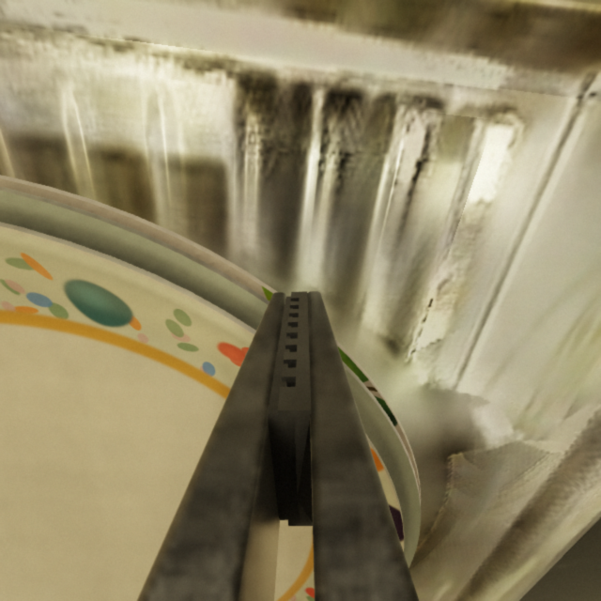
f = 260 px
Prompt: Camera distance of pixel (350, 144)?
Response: 7.5 centimeters

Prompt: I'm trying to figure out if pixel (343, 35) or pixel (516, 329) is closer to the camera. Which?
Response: pixel (343, 35)

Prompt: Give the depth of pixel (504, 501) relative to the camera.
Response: 14.3 centimeters

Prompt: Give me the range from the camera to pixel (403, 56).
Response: 6.7 centimeters

